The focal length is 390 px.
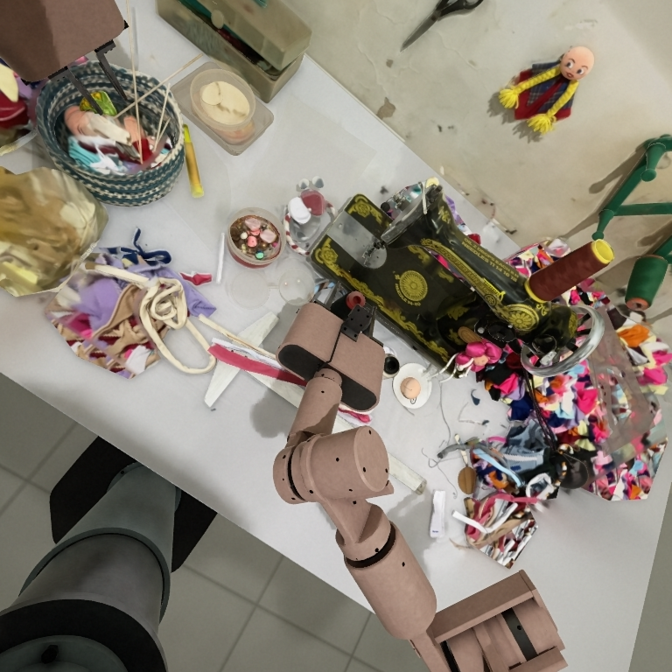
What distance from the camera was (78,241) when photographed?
0.599m

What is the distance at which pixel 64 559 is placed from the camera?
0.456 m

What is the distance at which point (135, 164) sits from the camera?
65.3 centimetres

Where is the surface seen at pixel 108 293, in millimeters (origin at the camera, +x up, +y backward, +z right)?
(63, -586, -339)

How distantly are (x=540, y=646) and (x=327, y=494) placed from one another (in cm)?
28.1

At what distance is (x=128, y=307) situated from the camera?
60.4cm

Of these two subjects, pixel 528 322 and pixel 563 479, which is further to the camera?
pixel 563 479

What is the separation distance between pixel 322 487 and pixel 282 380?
36.3 centimetres

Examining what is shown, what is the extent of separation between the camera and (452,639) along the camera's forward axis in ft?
1.399

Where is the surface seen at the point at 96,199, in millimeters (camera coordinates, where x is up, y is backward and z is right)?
(224, -648, -394)

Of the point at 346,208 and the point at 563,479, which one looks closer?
the point at 346,208

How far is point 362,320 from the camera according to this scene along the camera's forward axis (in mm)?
557

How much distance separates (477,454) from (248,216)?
0.651 metres

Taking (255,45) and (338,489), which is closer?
(338,489)

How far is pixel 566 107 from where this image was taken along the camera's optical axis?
70.2 cm

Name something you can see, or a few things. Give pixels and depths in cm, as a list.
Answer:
- rag doll [546,100]: 70.2 cm
- dark red thread cone [568,264]: 55.0 cm
- black sewing machine [415,298]: 77.3 cm

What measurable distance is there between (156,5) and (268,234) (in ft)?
1.640

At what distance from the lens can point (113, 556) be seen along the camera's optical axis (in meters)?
0.461
